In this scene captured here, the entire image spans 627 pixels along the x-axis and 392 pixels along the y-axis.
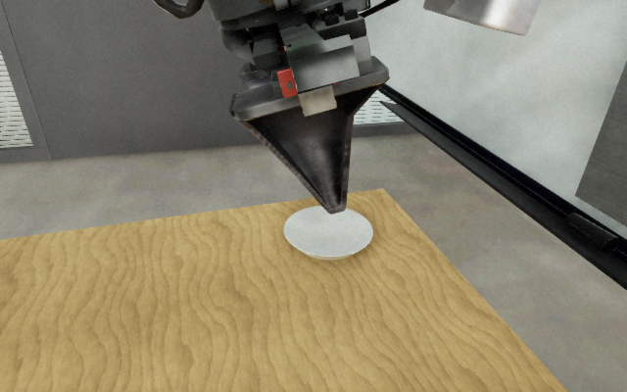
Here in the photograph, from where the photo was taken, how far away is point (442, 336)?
181mm

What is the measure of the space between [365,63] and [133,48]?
1.892 metres

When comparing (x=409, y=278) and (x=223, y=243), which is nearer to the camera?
(x=409, y=278)

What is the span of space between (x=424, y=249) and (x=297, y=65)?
157 mm

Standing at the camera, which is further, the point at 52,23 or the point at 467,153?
the point at 52,23

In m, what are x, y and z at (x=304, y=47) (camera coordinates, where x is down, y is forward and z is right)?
(-0.039, 0.110, -0.002)

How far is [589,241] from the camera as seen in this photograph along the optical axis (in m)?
0.298

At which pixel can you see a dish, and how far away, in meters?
[351, 237], 0.235 meters

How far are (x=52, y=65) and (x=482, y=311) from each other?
2.023 m

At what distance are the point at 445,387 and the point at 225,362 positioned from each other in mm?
87

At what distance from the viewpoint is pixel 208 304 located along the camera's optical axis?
195 mm

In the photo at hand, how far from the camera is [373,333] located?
0.181m

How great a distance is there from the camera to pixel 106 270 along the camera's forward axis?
0.214 metres

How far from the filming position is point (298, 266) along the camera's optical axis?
0.722ft

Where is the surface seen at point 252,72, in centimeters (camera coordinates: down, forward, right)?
(-6.2, 20.7, -3.1)

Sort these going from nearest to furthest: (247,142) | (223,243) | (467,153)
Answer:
(223,243)
(467,153)
(247,142)

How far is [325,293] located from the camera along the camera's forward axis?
0.664 feet

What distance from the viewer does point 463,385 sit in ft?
0.525
